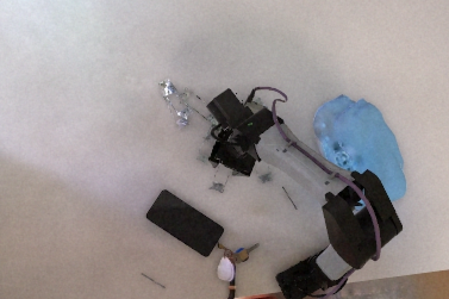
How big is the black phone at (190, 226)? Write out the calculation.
Physical size: about 16.5 cm
Endpoints: (154, 202), (216, 243)
Size in the image = sqrt((216 - 154)^2 + (243 - 202)^2) = 74 px
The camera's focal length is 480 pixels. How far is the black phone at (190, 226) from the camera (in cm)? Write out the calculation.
Distance = focal length * physical size / size in the image = 480 * 16.5 / 74 = 107.0 cm
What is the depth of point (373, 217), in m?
0.674
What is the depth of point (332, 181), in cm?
71.2
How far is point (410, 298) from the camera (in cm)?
125.2
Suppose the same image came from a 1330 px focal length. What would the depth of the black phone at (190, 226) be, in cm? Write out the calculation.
Distance = focal length * physical size / size in the image = 1330 * 16.5 / 74 = 296.6 cm
